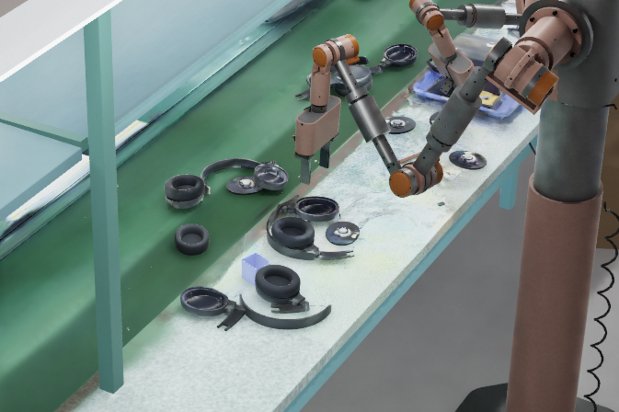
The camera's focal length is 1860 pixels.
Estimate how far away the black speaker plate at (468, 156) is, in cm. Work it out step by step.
Actual size ≈ 9.6 cm
Edge pixels: (448, 156), (486, 163)
Size in the image = √((486 − 448)² + (163 − 156)²) = 39 px
Depth = focal length × actual size ÷ size in the image = 1860 × 9.6 ÷ 39 = 457.8 cm
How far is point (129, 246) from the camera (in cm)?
425.0
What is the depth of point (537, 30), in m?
3.915
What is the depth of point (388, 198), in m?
4.465
